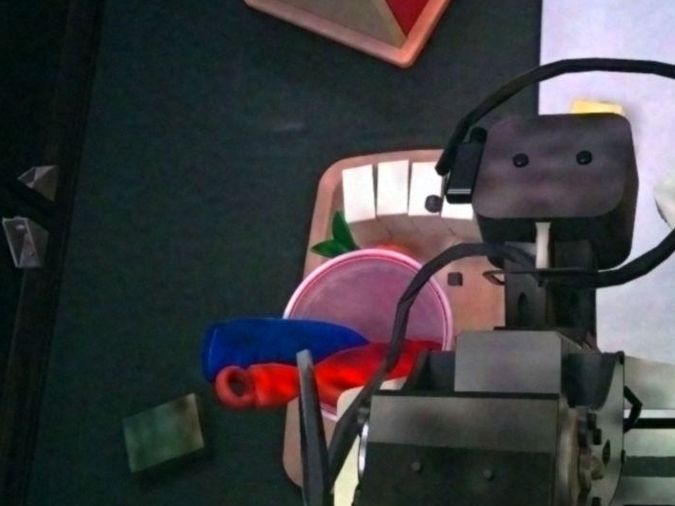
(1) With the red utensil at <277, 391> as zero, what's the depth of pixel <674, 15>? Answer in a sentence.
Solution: The range offset of pixel <674, 15> beyond the red utensil at <277, 391> is 14.8 centimeters.
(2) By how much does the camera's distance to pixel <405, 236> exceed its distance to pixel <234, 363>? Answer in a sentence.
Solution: The additional distance from the camera to pixel <405, 236>, beyond pixel <234, 363>, is 16.2 centimeters.
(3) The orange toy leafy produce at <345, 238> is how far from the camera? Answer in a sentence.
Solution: The estimated depth of the orange toy leafy produce at <345, 238> from the camera is 74.0 centimeters.
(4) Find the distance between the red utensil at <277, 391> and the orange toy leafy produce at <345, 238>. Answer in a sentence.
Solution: The Euclidean distance from the red utensil at <277, 391> to the orange toy leafy produce at <345, 238> measures 12.5 centimeters.
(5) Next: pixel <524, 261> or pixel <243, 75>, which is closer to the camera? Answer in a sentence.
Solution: Comparing how far pixel <524, 261> and pixel <243, 75> are from the camera, the nearer is pixel <524, 261>.
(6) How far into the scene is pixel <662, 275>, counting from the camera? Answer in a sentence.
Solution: In camera coordinates, pixel <662, 275> has a depth of 74.3 centimeters.
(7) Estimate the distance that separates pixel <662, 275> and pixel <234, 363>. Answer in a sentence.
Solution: The estimated distance from pixel <234, 363> to pixel <662, 275> is 26.8 centimeters.
